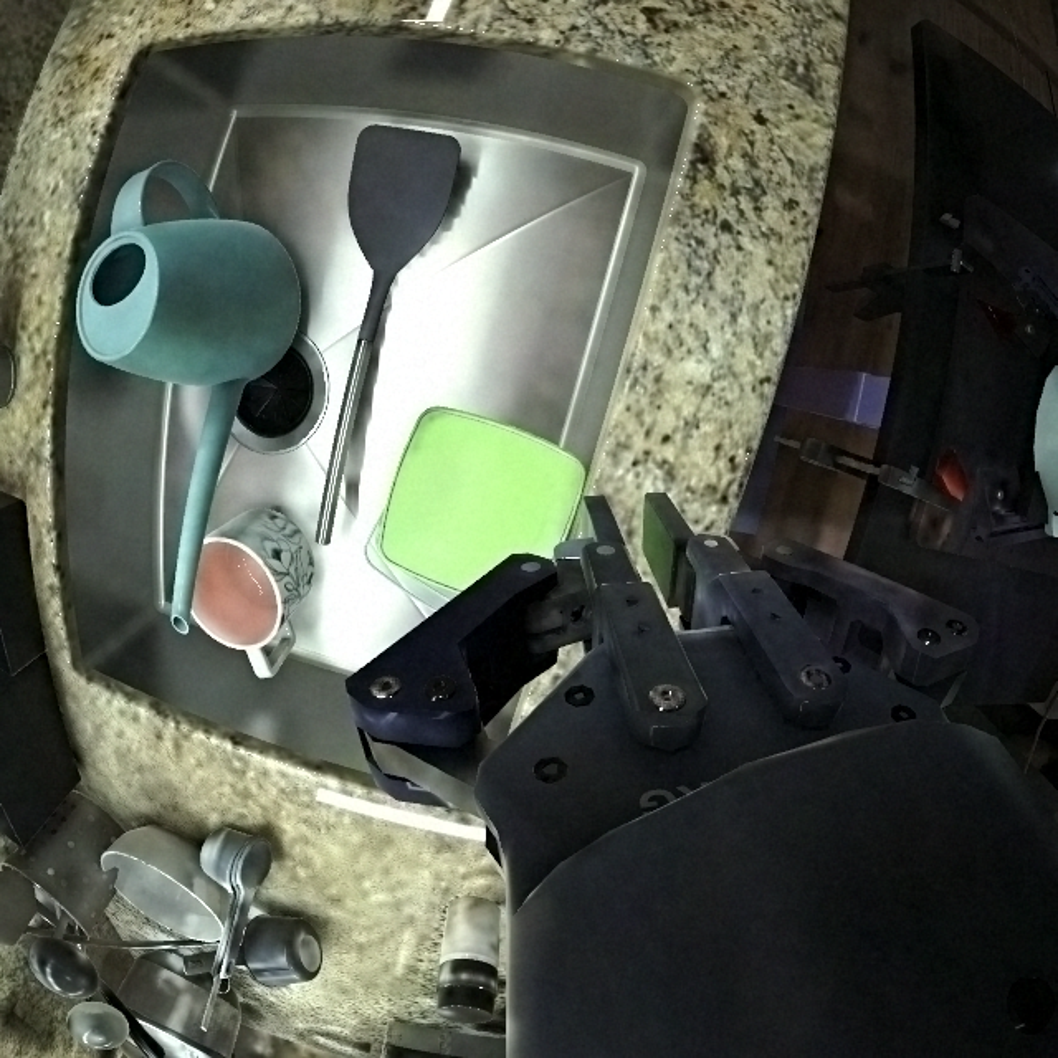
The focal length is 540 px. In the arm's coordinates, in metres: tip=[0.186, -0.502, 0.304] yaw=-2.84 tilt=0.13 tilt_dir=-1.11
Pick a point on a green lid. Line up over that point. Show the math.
Green lid: pixel (481, 470)
Going straight down, the gripper lands at: (567, 423)
Offset right in the picture ≈ -0.060 m
Offset up in the picture ≈ -0.010 m
Picture right, in the arm's axes = (cos(yaw), sin(yaw)) = (cos(-2.84), sin(-2.84)) = (-0.955, -0.297)
Picture up, in the arm's axes = (-sin(yaw), cos(yaw)) = (0.297, -0.955)
Move = offset right × picture right + offset up × picture up = -0.060 × (-0.955, -0.297) + (-0.010) × (0.297, -0.955) = (0.054, 0.027) m
Goal = tip + move = (0.186, -0.502) + (0.054, 0.027) = (0.240, -0.475) m
Length of the move = √(0.054² + 0.027²) = 0.060 m
Lined up to begin with (within 0.02 m)? 0.060 ≥ 0.02, so no
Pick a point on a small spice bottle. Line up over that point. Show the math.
Small spice bottle: pixel (475, 929)
Going straight down, the gripper lands at: (567, 423)
Offset right in the picture ≈ -0.096 m
Offset up in the picture ≈ -0.388 m
Picture right, in the arm's axes = (cos(yaw), sin(yaw)) = (cos(-2.84), sin(-2.84)) = (-0.955, -0.297)
Picture up, in the arm's axes = (-sin(yaw), cos(yaw)) = (0.297, -0.955)
Move = offset right × picture right + offset up × picture up = -0.096 × (-0.955, -0.297) + (-0.388) × (0.297, -0.955) = (-0.024, 0.399) m
Goal = tip + move = (0.186, -0.502) + (-0.024, 0.399) = (0.162, -0.103) m
Length of the move = √((-0.024)² + 0.399²) = 0.400 m
Lined up to begin with (within 0.02 m)? 0.400 ≥ 0.02, so no
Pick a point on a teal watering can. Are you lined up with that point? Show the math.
Teal watering can: pixel (151, 300)
Going straight down, the gripper lands at: (567, 423)
Offset right in the picture ≈ -0.252 m
Offset up in the picture ≈ 0.117 m
Picture right, in the arm's axes = (cos(yaw), sin(yaw)) = (cos(-2.84), sin(-2.84)) = (-0.955, -0.297)
Picture up, in the arm's axes = (-sin(yaw), cos(yaw)) = (0.297, -0.955)
Move = offset right × picture right + offset up × picture up = -0.252 × (-0.955, -0.297) + 0.117 × (0.297, -0.955) = (0.275, -0.037) m
Goal = tip + move = (0.186, -0.502) + (0.275, -0.037) = (0.461, -0.539) m
Length of the move = √(0.275² + (-0.037)²) = 0.277 m
Lined up (within 0.02 m)? 0.277 ≥ 0.02, so no
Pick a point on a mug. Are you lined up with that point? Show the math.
Mug: pixel (233, 590)
Going straight down, the gripper lands at: (567, 423)
Offset right in the picture ≈ -0.319 m
Offset up in the picture ≈ -0.131 m
Picture right, in the arm's axes = (cos(yaw), sin(yaw)) = (cos(-2.84), sin(-2.84)) = (-0.955, -0.297)
Picture up, in the arm's axes = (-sin(yaw), cos(yaw)) = (0.297, -0.955)
Move = offset right × picture right + offset up × picture up = -0.319 × (-0.955, -0.297) + (-0.131) × (0.297, -0.955) = (0.266, 0.220) m
Goal = tip + move = (0.186, -0.502) + (0.266, 0.220) = (0.452, -0.282) m
Length of the move = √(0.266² + 0.220²) = 0.345 m
Lined up (within 0.02 m)? 0.345 ≥ 0.02, so no
